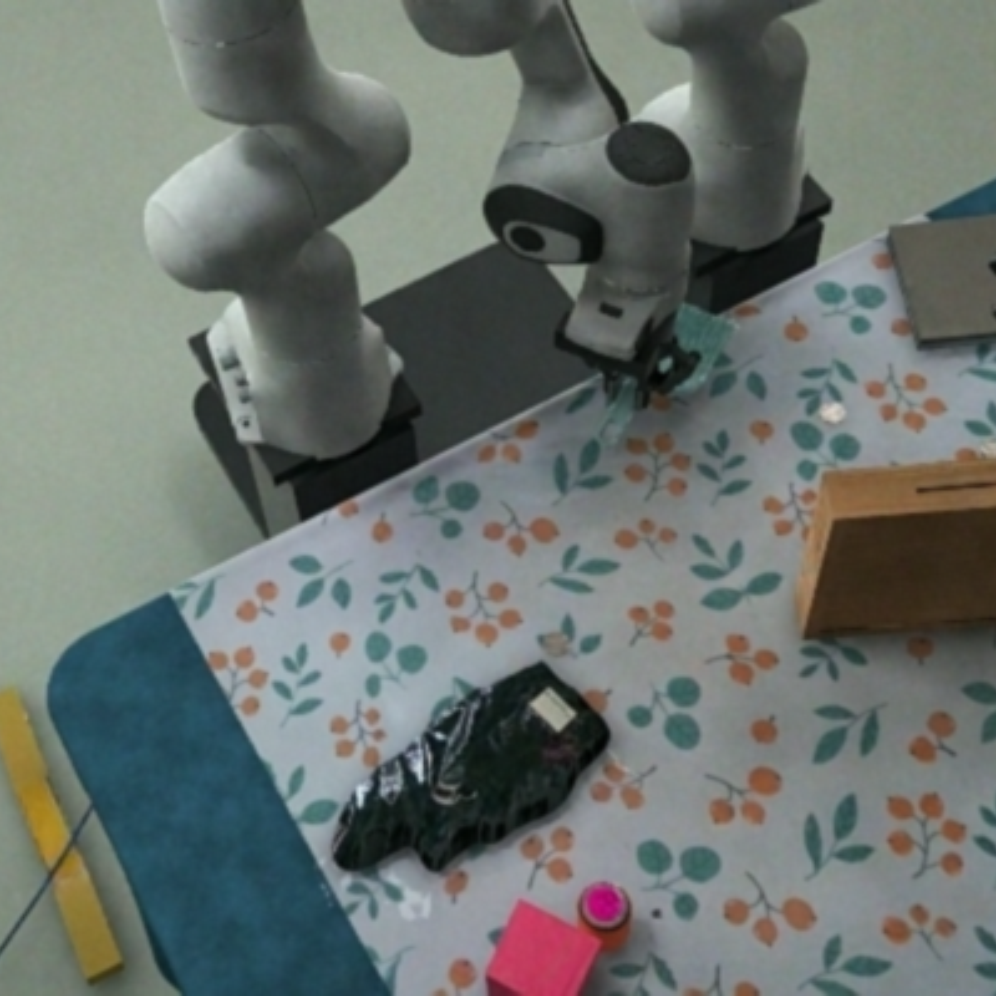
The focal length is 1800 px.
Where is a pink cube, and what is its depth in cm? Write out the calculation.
Position in the image: (526, 947)
Edge pixels: (498, 943), (582, 985)
Span in the image = sqrt((582 - 498)^2 + (985 - 943)^2) = 94 px
Physical span: about 7.5 cm
Depth = focal length * physical span / span in the image = 1800 * 7.5 / 94 = 143.6 cm
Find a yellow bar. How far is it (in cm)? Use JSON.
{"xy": [11, 740], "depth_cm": 244.4}
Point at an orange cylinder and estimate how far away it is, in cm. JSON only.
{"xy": [611, 900], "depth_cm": 149.2}
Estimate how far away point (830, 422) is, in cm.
178.3
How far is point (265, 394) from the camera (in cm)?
176.1
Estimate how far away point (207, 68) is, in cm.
140.9
